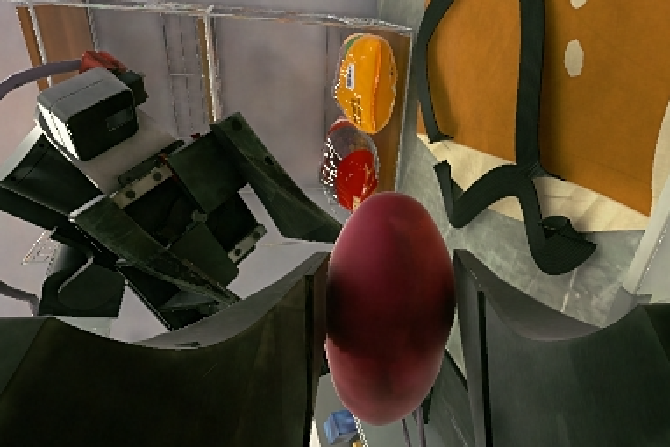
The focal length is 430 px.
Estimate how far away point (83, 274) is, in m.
0.34
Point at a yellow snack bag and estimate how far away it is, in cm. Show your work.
Pixel: (374, 69)
Edges: (356, 127), (375, 35)
Size in the image = √((375 - 356)² + (127 - 35)²) = 94 px
Real size ≈ 11.3 cm
Depth = focal length × real size / size in the image = 430 × 11.3 / 94 = 51.7 cm
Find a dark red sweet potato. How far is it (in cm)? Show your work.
Pixel: (390, 372)
Edges: (326, 306), (455, 310)
Size in the image = √((455 - 326)² + (310 - 306)²) = 129 px
Real size ≈ 4.2 cm
Depth = focal length × real size / size in the image = 430 × 4.2 / 129 = 14.0 cm
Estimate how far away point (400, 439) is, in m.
0.73
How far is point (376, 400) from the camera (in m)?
0.15
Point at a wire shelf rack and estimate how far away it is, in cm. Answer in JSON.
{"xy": [49, 18], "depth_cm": 46.9}
